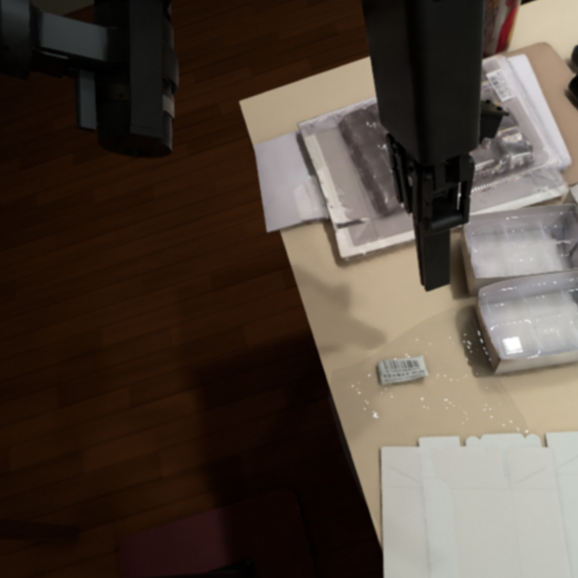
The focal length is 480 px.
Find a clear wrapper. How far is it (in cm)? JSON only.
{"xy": [405, 403], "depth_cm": 50.7}
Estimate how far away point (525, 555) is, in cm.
43.8
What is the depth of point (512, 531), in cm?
44.7
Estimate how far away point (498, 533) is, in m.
0.449
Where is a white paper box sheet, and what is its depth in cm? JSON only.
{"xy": [514, 543], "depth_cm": 44.3}
